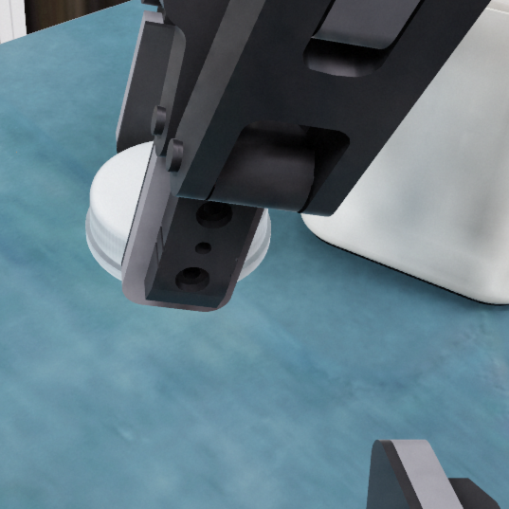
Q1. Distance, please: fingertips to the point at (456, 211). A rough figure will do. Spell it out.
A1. Thirty-four centimetres.

